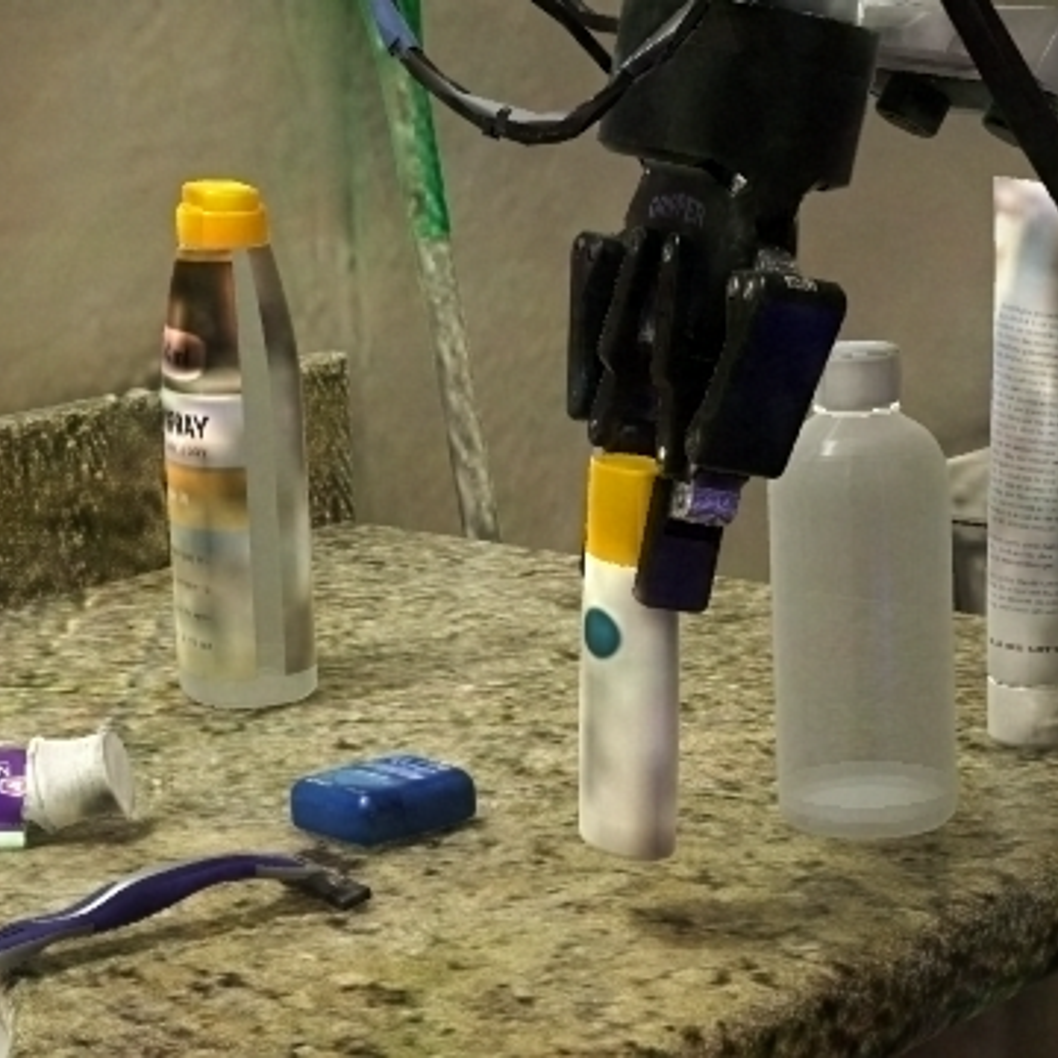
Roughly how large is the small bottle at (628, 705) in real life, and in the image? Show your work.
Real size ≈ 8.6 cm
Opposite edges: (628, 567), (628, 861)
Apparent size = 861 - 567 = 294 px
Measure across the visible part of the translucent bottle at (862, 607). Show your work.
Real size ≈ 13.8 cm
Opposite edges: (856, 405), (870, 839)
Apparent size = sqrt((870 - 856)^2 + (839 - 405)^2) = 434 px
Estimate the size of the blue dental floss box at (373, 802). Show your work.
Real size ≈ 6.0 cm
Opposite edges: (294, 823), (471, 778)
Apparent size = sqrt((471 - 294)^2 + (823 - 778)^2) = 183 px
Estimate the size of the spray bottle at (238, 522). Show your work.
Real size ≈ 17.3 cm
Opposite edges: (225, 247), (248, 707)
Apparent size = sqrt((248 - 225)^2 + (707 - 247)^2) = 461 px
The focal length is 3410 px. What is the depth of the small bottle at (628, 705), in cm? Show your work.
Distance = focal length * real size / apparent size = 3410 * 8.6 / 294 = 99.7 cm
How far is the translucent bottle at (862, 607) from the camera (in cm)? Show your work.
Distance = focal length * real size / apparent size = 3410 * 13.8 / 434 = 108.4 cm
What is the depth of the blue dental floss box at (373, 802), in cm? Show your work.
Distance = focal length * real size / apparent size = 3410 * 6.0 / 183 = 111.8 cm
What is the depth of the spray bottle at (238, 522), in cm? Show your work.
Distance = focal length * real size / apparent size = 3410 * 17.3 / 461 = 128.0 cm
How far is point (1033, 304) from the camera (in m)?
1.165
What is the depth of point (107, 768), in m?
1.117
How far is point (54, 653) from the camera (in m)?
1.385
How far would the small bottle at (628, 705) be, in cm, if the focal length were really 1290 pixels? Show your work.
Distance = focal length * real size / apparent size = 1290 * 8.6 / 294 = 37.7 cm
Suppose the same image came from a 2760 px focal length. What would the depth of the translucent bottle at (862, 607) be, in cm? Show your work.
Distance = focal length * real size / apparent size = 2760 * 13.8 / 434 = 87.8 cm
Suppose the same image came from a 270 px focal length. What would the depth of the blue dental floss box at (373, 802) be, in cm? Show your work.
Distance = focal length * real size / apparent size = 270 * 6.0 / 183 = 8.9 cm
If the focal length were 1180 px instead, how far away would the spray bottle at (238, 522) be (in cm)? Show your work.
Distance = focal length * real size / apparent size = 1180 * 17.3 / 461 = 44.3 cm
